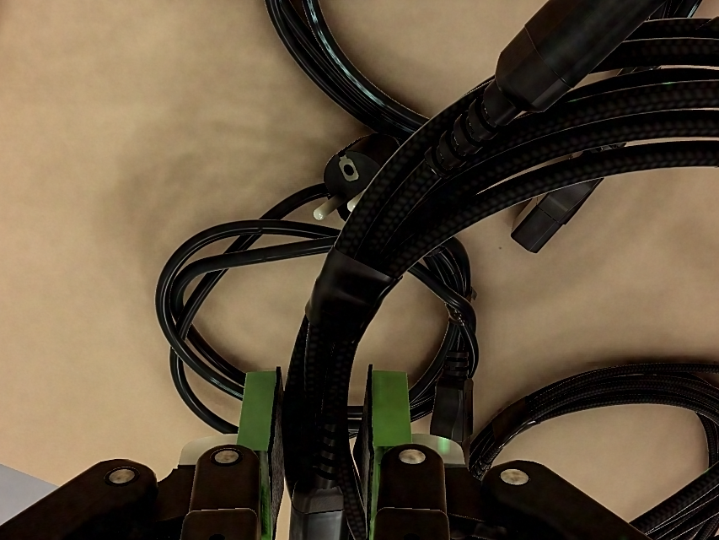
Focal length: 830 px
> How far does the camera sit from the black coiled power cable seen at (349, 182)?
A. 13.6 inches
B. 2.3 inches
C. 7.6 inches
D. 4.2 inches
A
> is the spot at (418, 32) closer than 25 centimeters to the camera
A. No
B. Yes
A
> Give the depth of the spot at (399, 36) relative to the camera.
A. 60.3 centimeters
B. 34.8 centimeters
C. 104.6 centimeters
B
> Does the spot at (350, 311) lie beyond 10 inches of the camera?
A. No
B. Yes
A
